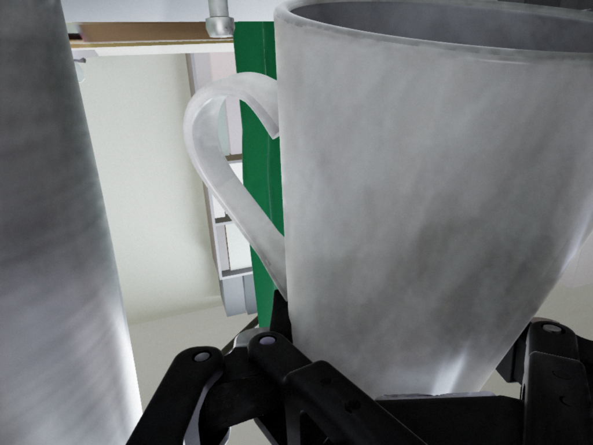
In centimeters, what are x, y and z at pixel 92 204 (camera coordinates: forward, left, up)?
(10.4, 5.5, 0.5)

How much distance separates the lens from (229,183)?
0.144 metres

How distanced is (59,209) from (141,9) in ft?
1.112

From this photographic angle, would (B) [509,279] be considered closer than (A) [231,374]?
Yes

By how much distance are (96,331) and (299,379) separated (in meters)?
0.057

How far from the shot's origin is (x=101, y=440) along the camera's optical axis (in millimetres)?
111

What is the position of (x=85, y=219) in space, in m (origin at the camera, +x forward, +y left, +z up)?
(0.100, 0.054, 0.001)

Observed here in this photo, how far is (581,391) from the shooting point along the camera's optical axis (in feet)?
0.274

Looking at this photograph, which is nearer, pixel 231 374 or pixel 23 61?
pixel 23 61

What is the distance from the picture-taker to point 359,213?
0.251 ft

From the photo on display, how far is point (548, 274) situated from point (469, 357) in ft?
0.091

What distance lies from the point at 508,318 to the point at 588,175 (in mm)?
37

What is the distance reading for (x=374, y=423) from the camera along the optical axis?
7.6cm

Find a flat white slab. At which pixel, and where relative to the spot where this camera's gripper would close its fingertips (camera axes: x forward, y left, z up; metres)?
(224, 24), offset (-0.018, 0.062, 0.111)

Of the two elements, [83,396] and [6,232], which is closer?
[6,232]

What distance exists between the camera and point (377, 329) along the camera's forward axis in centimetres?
9.2

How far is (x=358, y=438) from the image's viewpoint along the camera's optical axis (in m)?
0.074

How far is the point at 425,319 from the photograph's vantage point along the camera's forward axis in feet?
0.279
